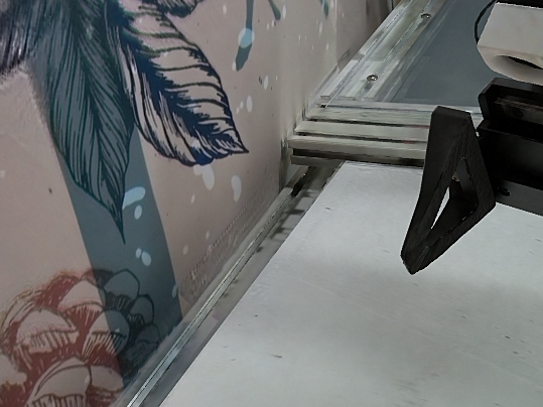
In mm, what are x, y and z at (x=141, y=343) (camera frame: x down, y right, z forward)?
(110, -102, 620)

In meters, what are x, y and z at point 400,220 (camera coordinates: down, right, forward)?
(0.013, 0.105, 0.654)

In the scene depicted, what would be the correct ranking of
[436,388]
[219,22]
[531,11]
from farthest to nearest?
[219,22] > [436,388] > [531,11]

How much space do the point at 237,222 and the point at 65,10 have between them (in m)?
0.307

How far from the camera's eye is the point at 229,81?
26.34 inches

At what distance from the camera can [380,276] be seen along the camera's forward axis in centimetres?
59.9

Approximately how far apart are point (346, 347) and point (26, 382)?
212 millimetres

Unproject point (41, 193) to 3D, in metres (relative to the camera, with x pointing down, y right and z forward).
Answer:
(-0.006, -0.142, 0.482)

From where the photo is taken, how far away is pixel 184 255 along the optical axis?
0.657m

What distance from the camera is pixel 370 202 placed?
681 mm

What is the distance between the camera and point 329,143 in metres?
0.780

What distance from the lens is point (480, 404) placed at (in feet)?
1.593

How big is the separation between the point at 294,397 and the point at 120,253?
163mm

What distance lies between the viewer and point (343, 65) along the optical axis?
951 mm

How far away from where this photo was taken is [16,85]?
1.472ft

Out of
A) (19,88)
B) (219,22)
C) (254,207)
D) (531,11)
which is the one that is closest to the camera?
(531,11)

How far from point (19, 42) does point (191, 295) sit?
0.302 metres

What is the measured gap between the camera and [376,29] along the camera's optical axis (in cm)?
101.5

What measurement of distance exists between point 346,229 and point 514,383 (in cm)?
20.3

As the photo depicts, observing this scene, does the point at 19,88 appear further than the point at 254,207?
No

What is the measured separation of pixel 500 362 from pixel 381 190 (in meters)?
0.220

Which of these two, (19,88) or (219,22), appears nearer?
(19,88)
